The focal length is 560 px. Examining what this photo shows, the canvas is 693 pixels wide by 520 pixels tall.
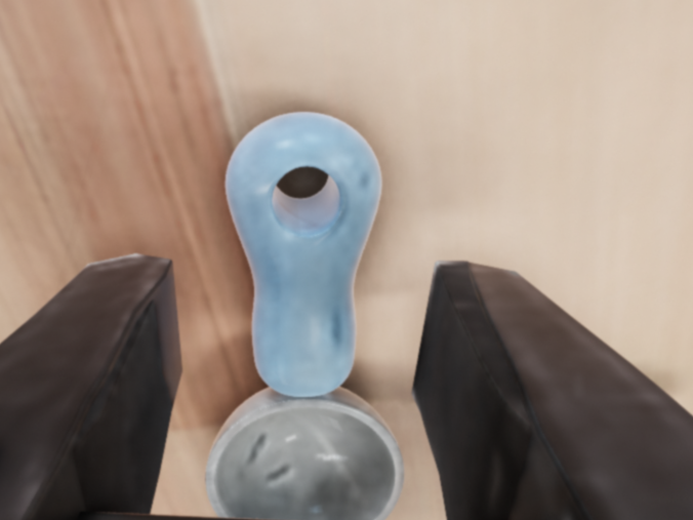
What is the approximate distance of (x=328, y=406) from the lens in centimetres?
9.6

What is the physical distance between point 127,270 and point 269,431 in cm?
5.6

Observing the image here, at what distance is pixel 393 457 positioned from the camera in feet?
0.34

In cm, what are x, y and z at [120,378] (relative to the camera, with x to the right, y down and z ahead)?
(-2.3, 1.2, 5.4)

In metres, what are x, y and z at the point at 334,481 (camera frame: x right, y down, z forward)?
(-0.003, 0.047, 0.117)

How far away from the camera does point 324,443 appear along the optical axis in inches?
4.65

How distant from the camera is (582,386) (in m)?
0.05

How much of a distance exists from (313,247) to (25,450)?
4.4cm

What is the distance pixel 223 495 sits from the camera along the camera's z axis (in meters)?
0.10

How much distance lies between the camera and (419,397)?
86 mm

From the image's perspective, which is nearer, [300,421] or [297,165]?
[297,165]

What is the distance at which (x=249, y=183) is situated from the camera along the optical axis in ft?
0.24

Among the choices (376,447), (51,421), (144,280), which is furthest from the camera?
(376,447)

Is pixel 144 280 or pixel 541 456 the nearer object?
pixel 541 456

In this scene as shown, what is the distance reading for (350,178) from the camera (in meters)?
0.07

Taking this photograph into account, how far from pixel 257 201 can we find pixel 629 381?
4.8cm

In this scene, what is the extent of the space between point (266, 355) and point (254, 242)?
0.02 metres

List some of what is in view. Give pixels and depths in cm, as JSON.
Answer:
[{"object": "blue-handled grey spoon", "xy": [276, 469], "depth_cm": 11.7}]
